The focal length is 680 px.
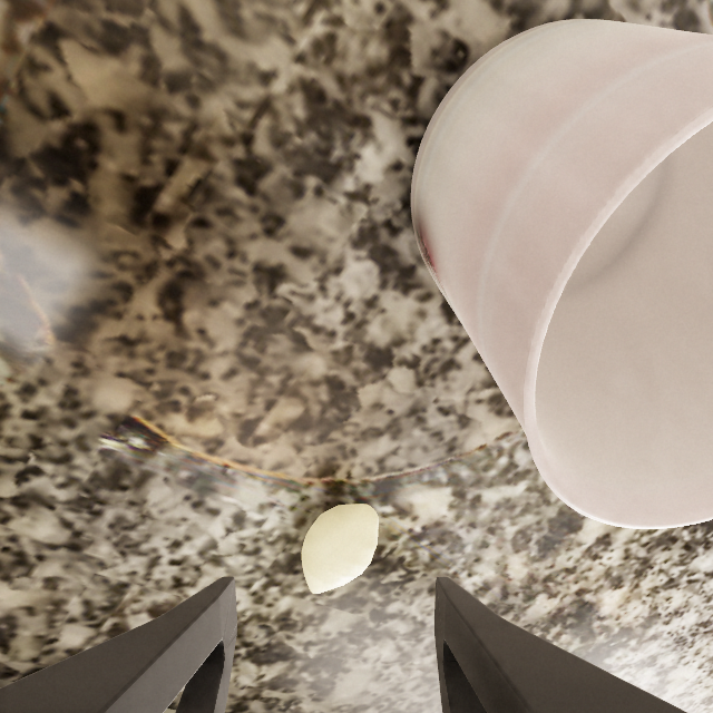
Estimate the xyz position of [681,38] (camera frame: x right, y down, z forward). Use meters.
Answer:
(0.063, -0.061, 0.131)

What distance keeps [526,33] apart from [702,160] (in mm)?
65

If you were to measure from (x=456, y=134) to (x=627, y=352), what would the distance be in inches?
3.20

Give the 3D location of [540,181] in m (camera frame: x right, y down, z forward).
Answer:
(0.033, -0.032, 0.123)

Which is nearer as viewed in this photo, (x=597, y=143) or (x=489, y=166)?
(x=597, y=143)

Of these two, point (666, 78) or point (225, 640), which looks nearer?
point (666, 78)

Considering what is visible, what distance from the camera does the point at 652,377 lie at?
7.25 inches

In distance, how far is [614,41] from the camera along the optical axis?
0.140m

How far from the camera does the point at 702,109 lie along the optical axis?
102 millimetres

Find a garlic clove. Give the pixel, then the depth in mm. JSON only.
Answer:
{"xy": [339, 529], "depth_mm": 224}

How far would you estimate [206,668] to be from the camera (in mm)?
137

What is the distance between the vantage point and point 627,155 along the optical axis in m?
0.107

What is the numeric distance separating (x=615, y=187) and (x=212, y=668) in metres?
0.117

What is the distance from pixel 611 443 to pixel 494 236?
66mm

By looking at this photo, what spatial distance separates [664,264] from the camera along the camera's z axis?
202 millimetres

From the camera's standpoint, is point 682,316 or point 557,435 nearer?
point 557,435

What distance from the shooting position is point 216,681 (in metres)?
0.135

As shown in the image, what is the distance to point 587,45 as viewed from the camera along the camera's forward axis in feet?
0.471
